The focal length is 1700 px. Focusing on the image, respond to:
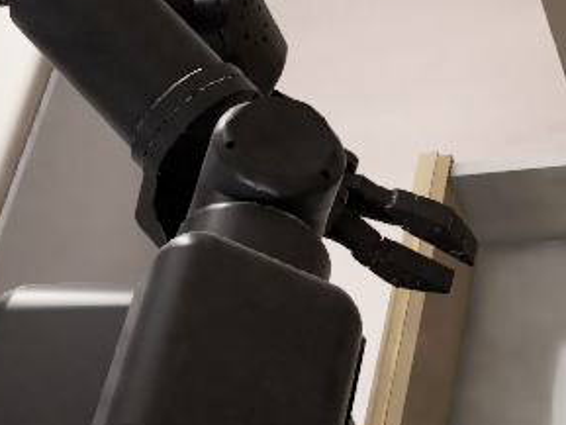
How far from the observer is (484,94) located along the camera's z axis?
2771 millimetres

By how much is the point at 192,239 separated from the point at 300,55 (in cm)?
217.4

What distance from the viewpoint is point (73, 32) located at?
111.7cm

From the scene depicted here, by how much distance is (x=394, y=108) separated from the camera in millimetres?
2824

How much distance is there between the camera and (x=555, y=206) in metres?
1.738

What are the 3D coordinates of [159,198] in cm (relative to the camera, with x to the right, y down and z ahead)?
(-8.1, -0.9, 112.3)

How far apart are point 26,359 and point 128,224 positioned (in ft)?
5.461

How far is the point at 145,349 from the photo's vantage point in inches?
31.35

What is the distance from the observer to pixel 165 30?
111.0cm

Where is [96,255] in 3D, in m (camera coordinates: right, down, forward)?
(-0.275, 0.064, 2.524)

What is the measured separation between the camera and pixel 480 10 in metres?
2.905

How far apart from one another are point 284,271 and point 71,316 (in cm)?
18.2

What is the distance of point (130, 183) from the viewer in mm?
2641

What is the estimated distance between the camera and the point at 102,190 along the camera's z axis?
2.557 m

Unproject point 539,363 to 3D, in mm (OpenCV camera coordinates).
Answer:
(257, 151, 1687)

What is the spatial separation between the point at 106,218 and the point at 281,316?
5.758 ft
